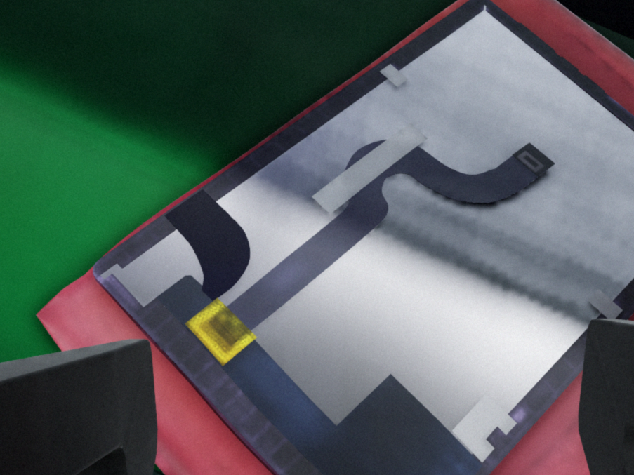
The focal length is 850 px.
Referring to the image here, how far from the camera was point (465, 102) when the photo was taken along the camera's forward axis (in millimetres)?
378

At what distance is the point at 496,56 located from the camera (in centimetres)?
39.4

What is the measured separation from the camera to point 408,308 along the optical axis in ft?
1.06

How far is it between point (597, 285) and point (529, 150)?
0.215 ft

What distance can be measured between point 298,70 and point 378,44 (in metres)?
0.04

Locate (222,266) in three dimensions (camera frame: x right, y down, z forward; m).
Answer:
(-0.035, 0.011, 0.320)

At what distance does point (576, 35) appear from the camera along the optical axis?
412 millimetres

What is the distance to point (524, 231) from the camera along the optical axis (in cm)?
34.9

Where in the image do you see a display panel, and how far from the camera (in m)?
[327, 243], 0.332 m

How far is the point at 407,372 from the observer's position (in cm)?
31.1

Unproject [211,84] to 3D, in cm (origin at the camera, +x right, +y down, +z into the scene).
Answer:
(-4.6, -6.7, 37.6)

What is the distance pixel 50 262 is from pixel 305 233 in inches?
3.82

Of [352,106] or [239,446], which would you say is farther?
[352,106]

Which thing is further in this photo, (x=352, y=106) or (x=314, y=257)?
(x=352, y=106)

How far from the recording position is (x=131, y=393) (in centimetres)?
8.9

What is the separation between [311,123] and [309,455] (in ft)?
0.46

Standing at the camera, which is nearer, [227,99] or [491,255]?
[491,255]

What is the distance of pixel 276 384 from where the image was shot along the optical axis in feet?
0.99
